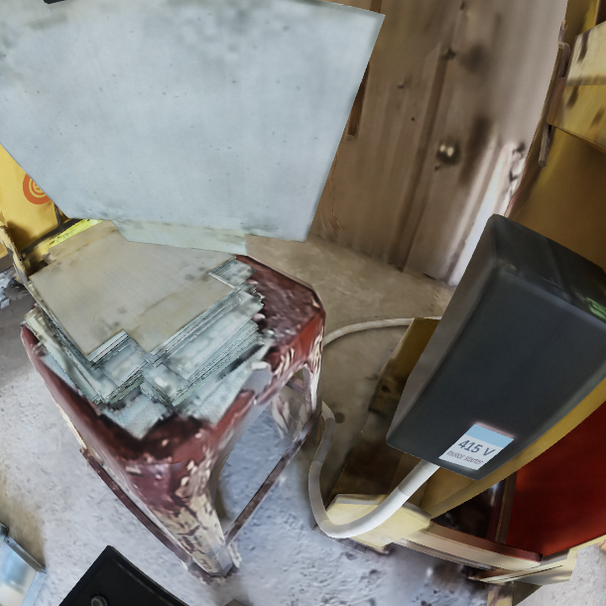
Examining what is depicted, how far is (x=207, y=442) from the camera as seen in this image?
268 mm

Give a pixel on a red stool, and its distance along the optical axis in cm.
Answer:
[120,432], 25.3 cm

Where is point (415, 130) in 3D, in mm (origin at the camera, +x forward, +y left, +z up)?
(1060, -418, 644)

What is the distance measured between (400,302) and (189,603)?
116.6 centimetres

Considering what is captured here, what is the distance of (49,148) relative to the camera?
0.141 m

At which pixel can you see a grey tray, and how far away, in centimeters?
(44,575), 37.7 centimeters

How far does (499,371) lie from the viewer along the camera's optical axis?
21.3 centimetres

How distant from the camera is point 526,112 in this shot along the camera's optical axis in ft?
2.680

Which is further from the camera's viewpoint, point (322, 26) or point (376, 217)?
point (376, 217)

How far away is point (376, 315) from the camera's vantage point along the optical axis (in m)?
1.151

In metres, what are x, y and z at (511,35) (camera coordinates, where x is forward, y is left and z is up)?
(0.678, -0.697, 0.898)

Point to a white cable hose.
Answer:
[392, 500]

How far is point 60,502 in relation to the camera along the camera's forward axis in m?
0.532

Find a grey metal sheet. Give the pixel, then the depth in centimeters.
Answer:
(93, 284), 32.4 centimeters

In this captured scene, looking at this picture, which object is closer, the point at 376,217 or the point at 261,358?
the point at 261,358

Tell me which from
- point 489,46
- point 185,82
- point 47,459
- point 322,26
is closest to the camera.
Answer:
point 322,26

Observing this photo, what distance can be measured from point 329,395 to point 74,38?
2.959 ft

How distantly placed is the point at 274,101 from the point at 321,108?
0.020m

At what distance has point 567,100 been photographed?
0.206 m

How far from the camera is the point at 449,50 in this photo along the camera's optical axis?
0.819 metres

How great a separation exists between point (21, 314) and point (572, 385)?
1.485 meters
